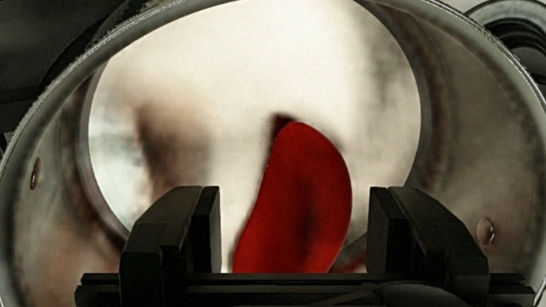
Estimate depth: the red vegetable at 303,179.

About 18.8cm from the camera.

Give the depth of the spot at pixel 49,7 relative to the camera.

I'd estimate 19.4cm.

What's the depth of the spot at pixel 423,151 in this frame?

Close to 20.7cm.

Is the spot at pixel 107,174 more distant from the camera than 39cm?

no

The spot at pixel 209,25 is how far from the camera?

Looks like 18.0cm.

